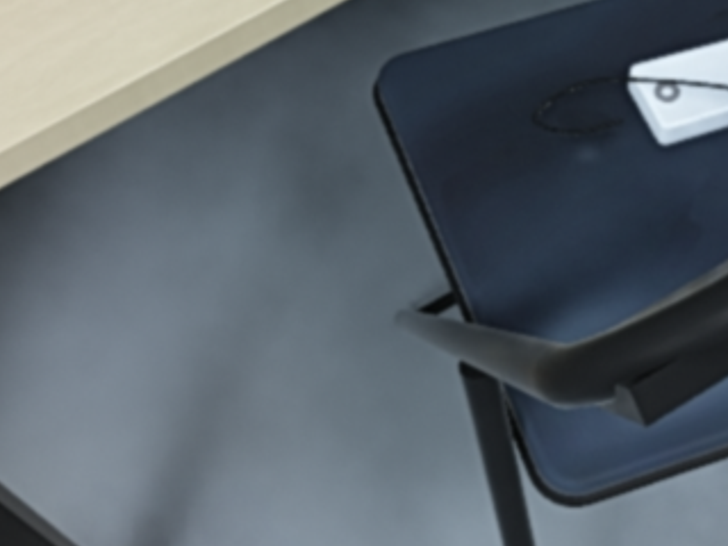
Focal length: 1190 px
For this image, is the camera closer to the surface at (224, 242) or not, when compared with the black chair at pixel (617, 269)? Yes or no?
Answer:
No
i need the depth for the surface at (151, 474)
Answer:
1.3 m
Give me the direct distance from the surface at (378, 310) to the black chair at pixel (617, 269).
Answer:
0.5 m
In the actual world, the surface at (287, 524) is how far from the surface at (224, 242)?
Answer:
0.4 m
Is the surface at (378, 310) more than 2 m from where the picture was taken? Yes or no?
Answer:
No
Can you see whether the surface at (321, 221) or the surface at (601, 278) is farther from the camera?
Answer:
The surface at (321, 221)
Judge whether the surface at (278, 369) lies more than 2 m away from the camera. Yes or no?
Answer:
No
Can you estimate how far the surface at (278, 369) is from the surface at (601, 278)?
Answer:
0.6 m
